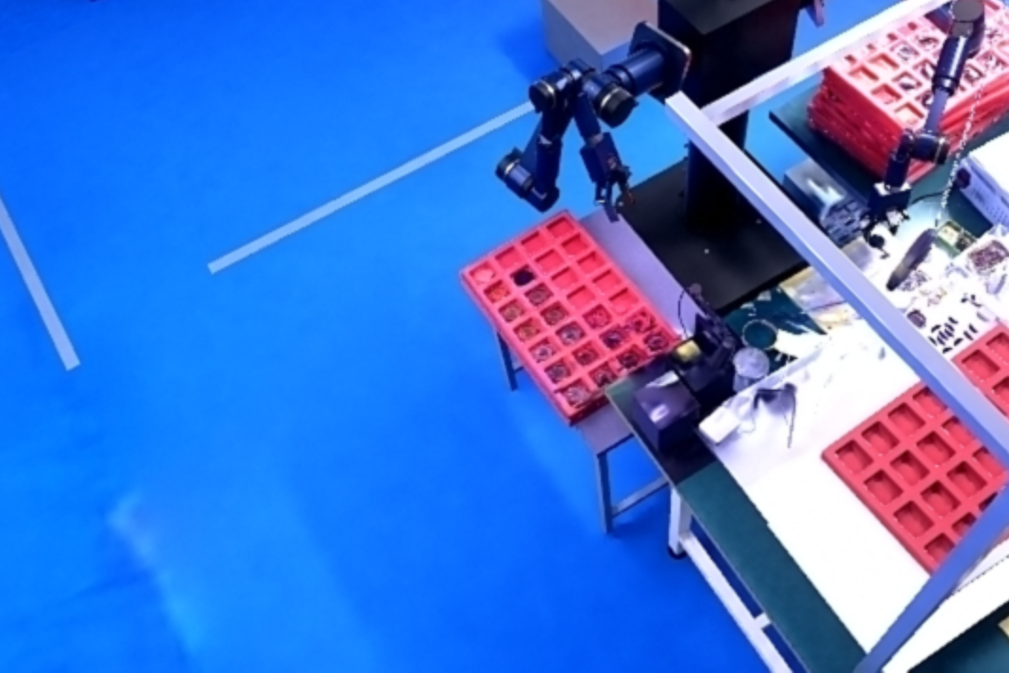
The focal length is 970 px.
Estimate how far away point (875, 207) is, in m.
2.320
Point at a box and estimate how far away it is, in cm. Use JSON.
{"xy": [660, 401], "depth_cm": 215.9}
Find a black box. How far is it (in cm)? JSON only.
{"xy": [703, 375], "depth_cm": 219.2}
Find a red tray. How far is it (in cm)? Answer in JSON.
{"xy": [567, 256], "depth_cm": 262.5}
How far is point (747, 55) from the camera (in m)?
2.378
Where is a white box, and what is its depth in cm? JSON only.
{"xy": [1000, 186], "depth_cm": 236.5}
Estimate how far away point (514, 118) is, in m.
3.841
